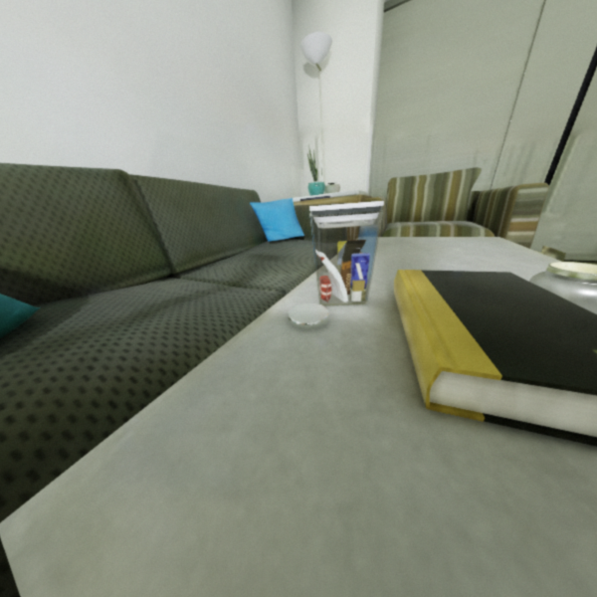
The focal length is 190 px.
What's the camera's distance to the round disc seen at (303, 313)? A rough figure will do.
30 cm.
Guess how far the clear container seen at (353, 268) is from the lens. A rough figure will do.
30 cm.
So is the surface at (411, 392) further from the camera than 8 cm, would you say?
Yes.
